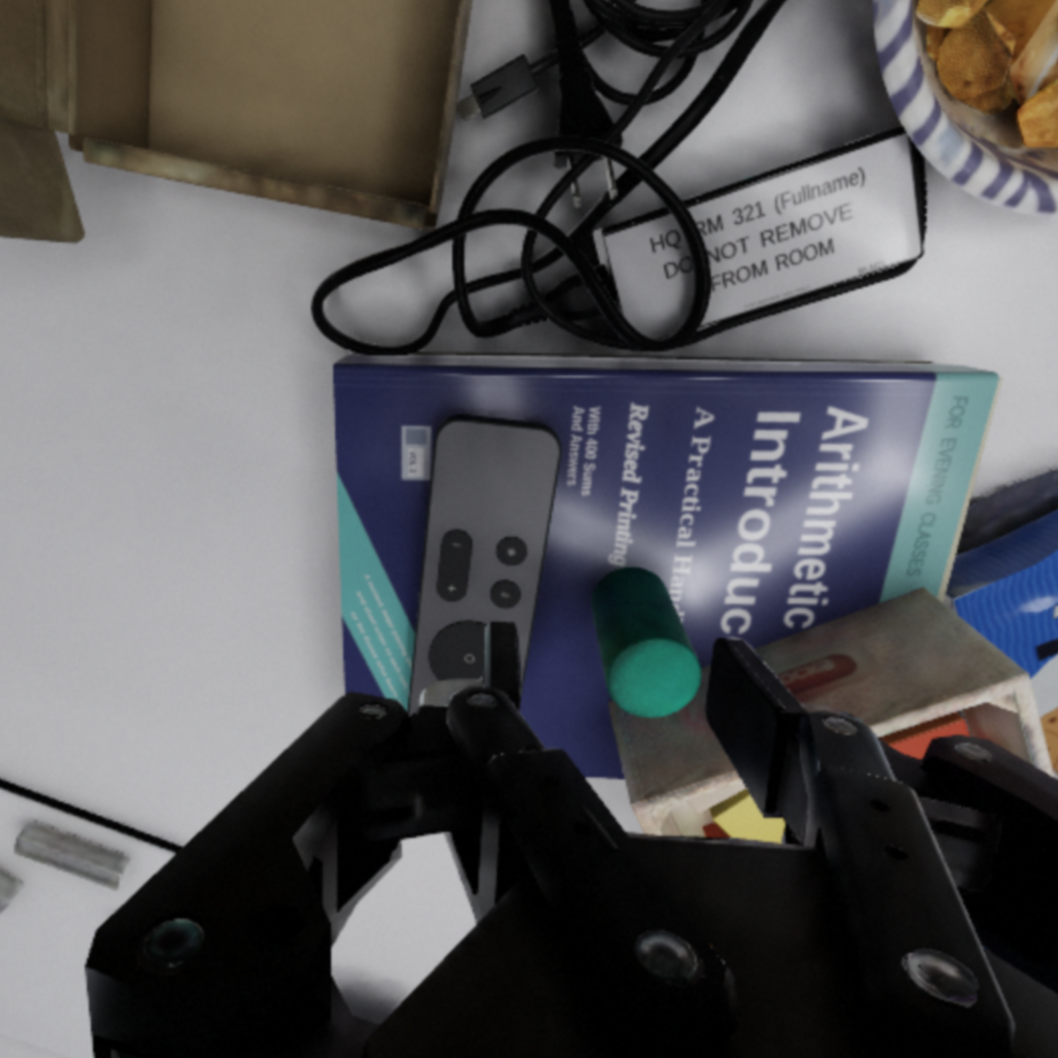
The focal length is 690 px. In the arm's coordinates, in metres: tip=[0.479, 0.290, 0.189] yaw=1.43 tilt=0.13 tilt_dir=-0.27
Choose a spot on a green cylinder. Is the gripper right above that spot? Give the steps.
Green cylinder: at (635, 673)
Where the gripper would land: (571, 512)
Gap right in the picture ≈ 0.019 m
Gap up in the picture ≈ -0.034 m
Picture right, in the arm's axes = (cos(yaw), sin(yaw)) = (cos(1.43), sin(1.43)) = (0.140, 0.990)
Picture up, in the arm's axes = (-sin(yaw), cos(yaw)) = (-0.990, 0.140)
Move = gap right × picture right + gap up × picture up = 0.019 × (0.140, 0.990) + (-0.034) × (-0.990, 0.140) = (0.036, 0.014) m
Goal = tip + move = (0.479, 0.290) + (0.036, 0.014) = (0.515, 0.304) m
Distance to move = √(0.036² + 0.014²) = 0.039 m
Lined up (within 0.02 m)? 0.039 ≥ 0.02, so no
